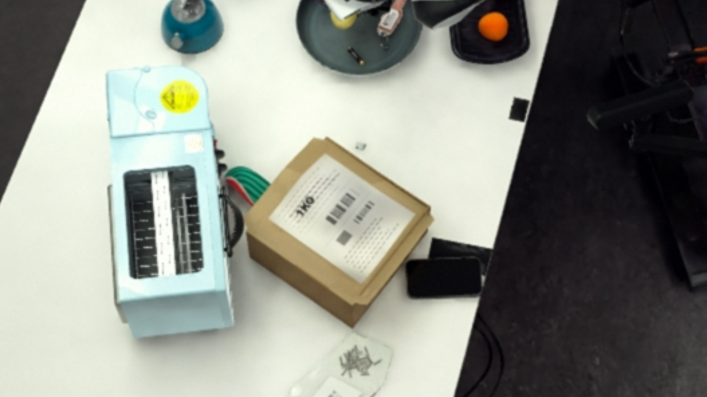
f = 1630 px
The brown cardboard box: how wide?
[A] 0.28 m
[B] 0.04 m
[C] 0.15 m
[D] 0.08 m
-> [A]
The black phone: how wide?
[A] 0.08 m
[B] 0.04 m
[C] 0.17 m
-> [A]
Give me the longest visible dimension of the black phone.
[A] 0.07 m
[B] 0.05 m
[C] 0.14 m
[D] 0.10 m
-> [C]
